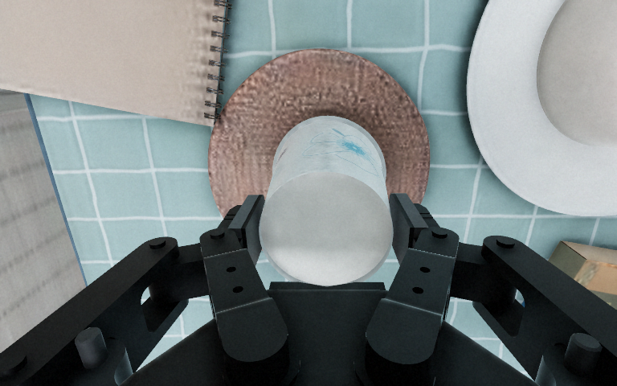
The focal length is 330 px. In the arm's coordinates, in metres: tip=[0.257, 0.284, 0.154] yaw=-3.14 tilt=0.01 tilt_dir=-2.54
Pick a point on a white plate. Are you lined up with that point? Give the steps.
White plate: pixel (503, 119)
Where the gripper would land: (324, 165)
Offset right in the image: about 0.116 m
Offset up in the image: about 0.029 m
Image right, in the arm's axes = (cos(yaw), sin(yaw)) = (cos(-3.14), sin(-3.14)) = (-1.000, -0.002)
Image up, in the arm's axes = (-sin(yaw), cos(yaw)) = (0.002, -1.000)
Move = offset right * image right + offset up * image up = 0.116 * (-1.000, -0.002) + 0.029 * (0.002, -1.000) = (-0.116, -0.029) m
Goal = tip + move = (0.257, 0.284) + (-0.116, -0.029) = (0.141, 0.255) m
Length of the move = sqrt((-0.116)^2 + (-0.029)^2) = 0.120 m
Lined up (within 0.02 m)? 0.120 >= 0.02, so no
